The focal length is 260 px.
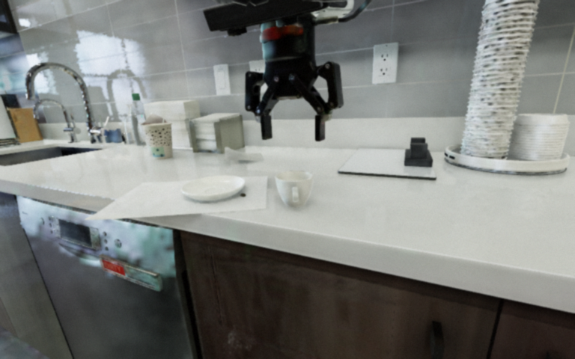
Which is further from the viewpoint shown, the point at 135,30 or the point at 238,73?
the point at 135,30

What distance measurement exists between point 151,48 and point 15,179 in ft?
2.410

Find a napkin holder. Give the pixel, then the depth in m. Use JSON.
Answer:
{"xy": [229, 134], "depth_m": 0.917}

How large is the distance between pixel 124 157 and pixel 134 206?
580 millimetres

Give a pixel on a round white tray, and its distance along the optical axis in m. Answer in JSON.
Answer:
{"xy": [454, 159], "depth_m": 0.615}

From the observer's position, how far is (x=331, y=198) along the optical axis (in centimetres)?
44.7

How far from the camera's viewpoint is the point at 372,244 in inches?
12.05

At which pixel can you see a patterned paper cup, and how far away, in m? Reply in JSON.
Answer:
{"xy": [162, 132], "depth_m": 0.819}

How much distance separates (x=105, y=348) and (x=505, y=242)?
3.142 ft

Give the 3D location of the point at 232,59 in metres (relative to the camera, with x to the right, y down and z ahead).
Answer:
(-0.209, -0.457, 0.976)

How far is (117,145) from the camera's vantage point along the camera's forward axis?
123.2cm

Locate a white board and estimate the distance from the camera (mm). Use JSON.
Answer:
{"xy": [374, 163], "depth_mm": 646}

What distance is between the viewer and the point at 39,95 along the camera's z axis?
5.147ft

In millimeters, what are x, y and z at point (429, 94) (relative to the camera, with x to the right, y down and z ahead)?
(416, -249, 752)

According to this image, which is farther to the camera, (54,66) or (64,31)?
(64,31)

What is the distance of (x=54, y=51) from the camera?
1.392 meters

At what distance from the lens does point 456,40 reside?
2.269 ft

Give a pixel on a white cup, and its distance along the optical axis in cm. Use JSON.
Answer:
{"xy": [298, 182], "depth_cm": 38.9}

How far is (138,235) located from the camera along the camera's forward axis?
1.639 ft

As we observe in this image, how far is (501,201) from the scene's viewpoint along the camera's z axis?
403mm

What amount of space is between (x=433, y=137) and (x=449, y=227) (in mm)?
528

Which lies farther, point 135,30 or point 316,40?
point 135,30
